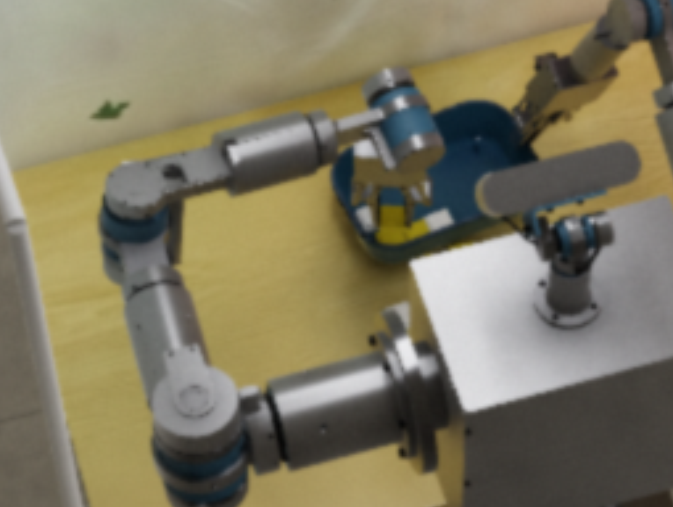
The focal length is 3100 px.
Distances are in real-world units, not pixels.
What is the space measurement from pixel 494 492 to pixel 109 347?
0.755 metres

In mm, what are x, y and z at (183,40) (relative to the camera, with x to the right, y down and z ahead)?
(-183, -255, 3714)

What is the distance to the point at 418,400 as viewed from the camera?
299.6 centimetres

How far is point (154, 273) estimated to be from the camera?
3212 mm

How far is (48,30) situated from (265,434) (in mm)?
790

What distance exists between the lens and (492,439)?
3015mm

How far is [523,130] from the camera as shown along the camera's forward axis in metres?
3.712

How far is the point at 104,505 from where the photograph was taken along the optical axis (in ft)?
11.815

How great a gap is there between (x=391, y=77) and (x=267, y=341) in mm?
505

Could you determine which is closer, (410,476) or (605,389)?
(605,389)

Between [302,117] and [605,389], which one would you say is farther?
[302,117]

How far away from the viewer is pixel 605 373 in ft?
9.761

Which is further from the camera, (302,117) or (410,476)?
(410,476)

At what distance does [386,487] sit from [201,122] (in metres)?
0.566

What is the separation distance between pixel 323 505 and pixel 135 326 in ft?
1.642

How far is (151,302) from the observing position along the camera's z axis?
3.186 meters

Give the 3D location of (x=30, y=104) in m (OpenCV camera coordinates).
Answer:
(-0.368, -0.179, 3.735)

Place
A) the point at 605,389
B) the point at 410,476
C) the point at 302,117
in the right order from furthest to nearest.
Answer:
the point at 410,476, the point at 302,117, the point at 605,389

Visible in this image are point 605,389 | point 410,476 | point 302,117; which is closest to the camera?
point 605,389

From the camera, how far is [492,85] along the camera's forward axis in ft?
12.824

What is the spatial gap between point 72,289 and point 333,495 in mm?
426

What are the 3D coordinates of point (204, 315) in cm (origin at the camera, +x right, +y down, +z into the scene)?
(-15.9, 7.5, 373.6)

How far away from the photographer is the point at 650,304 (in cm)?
301.6
